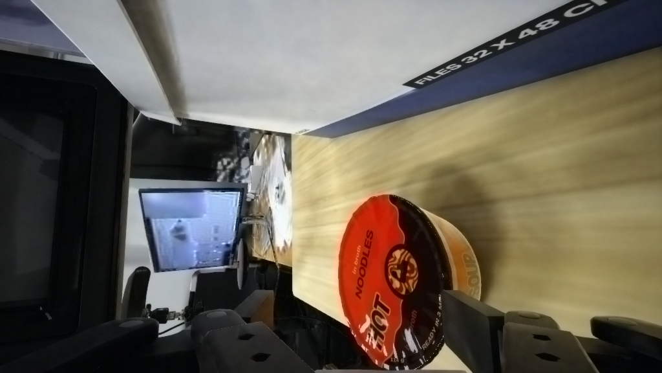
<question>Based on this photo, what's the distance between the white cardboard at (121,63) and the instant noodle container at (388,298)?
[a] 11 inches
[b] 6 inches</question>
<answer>[a] 11 inches</answer>
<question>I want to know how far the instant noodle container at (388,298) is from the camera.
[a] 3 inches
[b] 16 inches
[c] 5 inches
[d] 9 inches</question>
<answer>[d] 9 inches</answer>
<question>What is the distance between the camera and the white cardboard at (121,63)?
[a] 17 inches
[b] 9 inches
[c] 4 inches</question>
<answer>[b] 9 inches</answer>
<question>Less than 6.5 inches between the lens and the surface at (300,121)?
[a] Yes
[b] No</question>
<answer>[b] No</answer>
